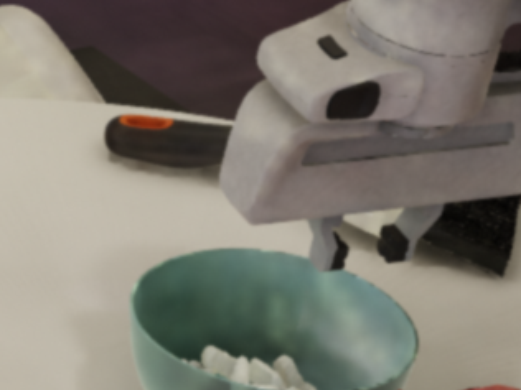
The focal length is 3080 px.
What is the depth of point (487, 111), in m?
1.759
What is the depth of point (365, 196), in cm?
175.5
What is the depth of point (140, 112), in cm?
217.9
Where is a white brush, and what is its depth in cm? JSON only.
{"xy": [160, 140], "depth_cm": 208.9}
